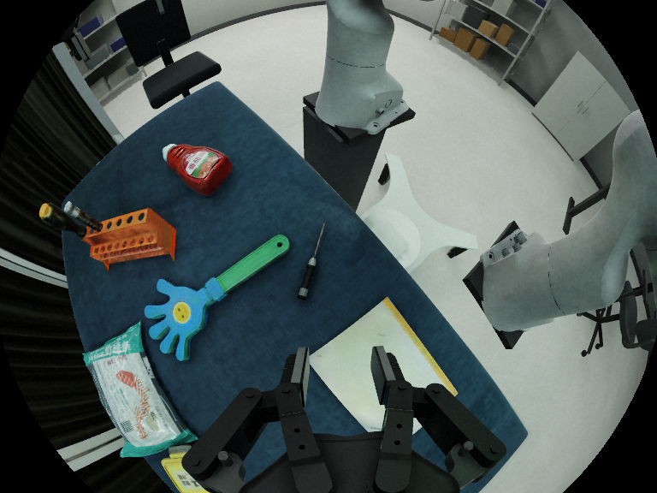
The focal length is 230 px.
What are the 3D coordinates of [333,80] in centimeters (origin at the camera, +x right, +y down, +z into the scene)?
(0.8, -29.7, 34.5)

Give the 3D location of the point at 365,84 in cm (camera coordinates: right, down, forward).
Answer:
(6.5, -28.4, 34.0)

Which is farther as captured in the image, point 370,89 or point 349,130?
point 349,130

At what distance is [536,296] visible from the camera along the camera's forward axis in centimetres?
22.8

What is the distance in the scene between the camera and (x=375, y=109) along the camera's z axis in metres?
0.403

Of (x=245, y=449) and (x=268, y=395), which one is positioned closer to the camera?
(x=245, y=449)

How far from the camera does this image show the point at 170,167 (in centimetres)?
35.4

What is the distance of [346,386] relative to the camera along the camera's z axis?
0.288 m

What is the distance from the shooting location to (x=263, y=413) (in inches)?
3.79

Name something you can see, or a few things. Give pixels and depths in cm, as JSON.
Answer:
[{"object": "black screwdriver", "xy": [310, 271], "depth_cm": 33.2}, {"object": "red ketchup bottle", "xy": [214, 166], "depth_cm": 34.1}, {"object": "office chair", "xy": [177, 29], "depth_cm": 76.9}, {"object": "orange holder", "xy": [147, 229], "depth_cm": 28.4}]

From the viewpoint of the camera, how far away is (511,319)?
28.4 cm

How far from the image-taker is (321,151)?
526 millimetres

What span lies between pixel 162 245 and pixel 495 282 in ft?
1.750

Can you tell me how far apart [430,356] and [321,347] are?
16.8 centimetres

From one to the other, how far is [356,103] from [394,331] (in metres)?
0.394

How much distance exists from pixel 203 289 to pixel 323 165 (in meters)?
0.407

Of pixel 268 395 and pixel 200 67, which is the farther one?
pixel 200 67

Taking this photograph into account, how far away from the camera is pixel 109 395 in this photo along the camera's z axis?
0.196 m
